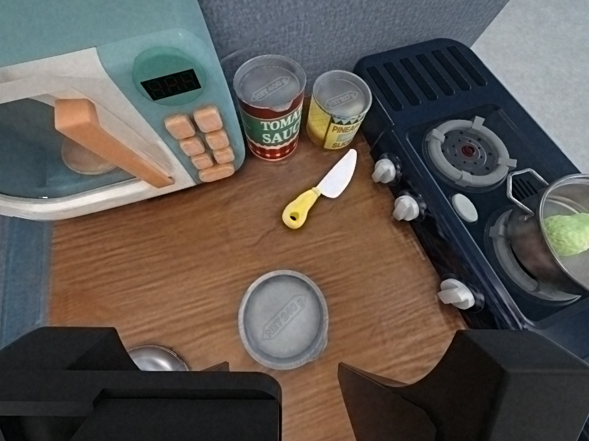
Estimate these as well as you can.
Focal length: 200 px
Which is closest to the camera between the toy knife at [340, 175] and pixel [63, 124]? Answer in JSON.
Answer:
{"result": "pixel [63, 124]"}
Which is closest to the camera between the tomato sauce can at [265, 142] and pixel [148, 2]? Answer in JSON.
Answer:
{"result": "pixel [148, 2]"}
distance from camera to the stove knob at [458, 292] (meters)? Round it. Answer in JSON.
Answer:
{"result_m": 0.19}
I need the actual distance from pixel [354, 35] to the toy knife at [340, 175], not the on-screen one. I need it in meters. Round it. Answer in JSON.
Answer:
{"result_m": 0.17}
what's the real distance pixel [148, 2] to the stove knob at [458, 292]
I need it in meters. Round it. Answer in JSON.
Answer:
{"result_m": 0.31}
